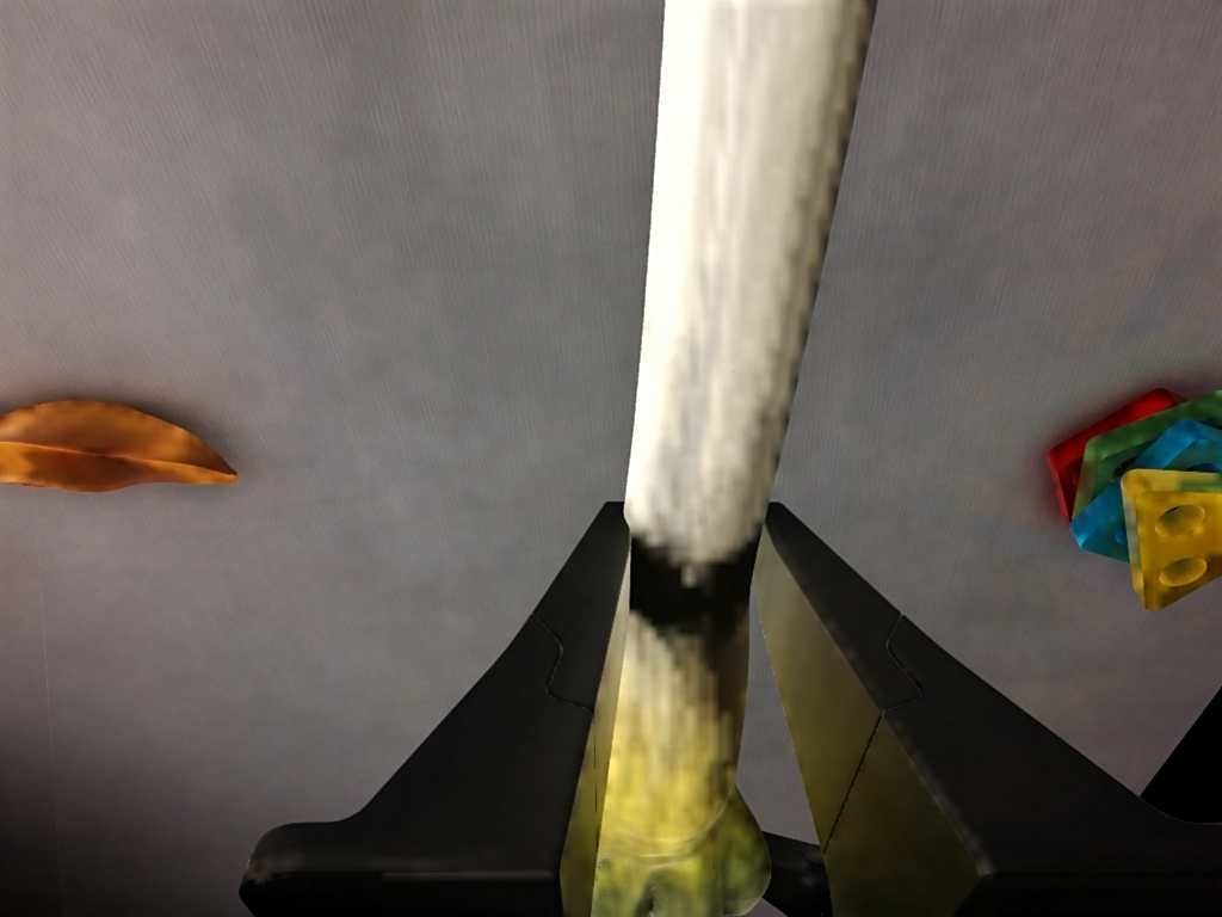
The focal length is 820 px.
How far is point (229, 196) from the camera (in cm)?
18.7
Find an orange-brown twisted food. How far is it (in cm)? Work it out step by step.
Pixel: (98, 443)
Edges: (119, 405), (119, 489)
Size in pixels = 489 - 405 = 84 px
Physical size ≈ 2.4 cm
Distance from the camera = focal length * physical size / size in pixels = 820 * 2.4 / 84 = 23.4 cm
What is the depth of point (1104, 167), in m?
0.184
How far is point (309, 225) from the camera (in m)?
0.192
